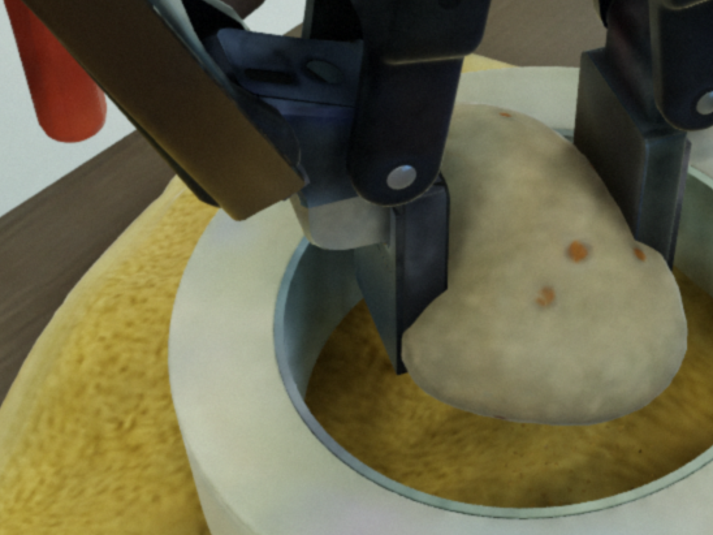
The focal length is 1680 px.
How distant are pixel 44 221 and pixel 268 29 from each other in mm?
1159

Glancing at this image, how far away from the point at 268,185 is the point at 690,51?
56mm

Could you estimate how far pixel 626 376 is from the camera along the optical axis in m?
0.234

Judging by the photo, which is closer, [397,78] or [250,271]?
[397,78]

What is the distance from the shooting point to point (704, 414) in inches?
10.66

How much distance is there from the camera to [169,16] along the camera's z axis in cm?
18.4

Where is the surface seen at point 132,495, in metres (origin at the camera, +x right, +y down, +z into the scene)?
(-0.036, 0.037, 0.272)

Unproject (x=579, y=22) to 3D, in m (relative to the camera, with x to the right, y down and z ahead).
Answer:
(0.051, -0.056, 0.378)

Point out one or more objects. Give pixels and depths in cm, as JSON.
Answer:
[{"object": "beige potato", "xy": [530, 275], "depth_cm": 23.0}]

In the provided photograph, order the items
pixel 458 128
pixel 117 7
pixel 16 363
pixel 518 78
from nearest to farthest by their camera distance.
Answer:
pixel 117 7 → pixel 458 128 → pixel 518 78 → pixel 16 363

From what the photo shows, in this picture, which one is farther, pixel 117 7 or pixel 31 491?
pixel 31 491

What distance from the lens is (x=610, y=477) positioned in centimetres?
25.9

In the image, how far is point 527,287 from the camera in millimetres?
230

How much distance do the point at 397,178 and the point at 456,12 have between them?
2.8 centimetres

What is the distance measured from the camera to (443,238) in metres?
0.225

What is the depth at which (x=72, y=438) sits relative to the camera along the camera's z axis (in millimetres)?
287

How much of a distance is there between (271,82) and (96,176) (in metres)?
0.151

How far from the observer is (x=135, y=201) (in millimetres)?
346
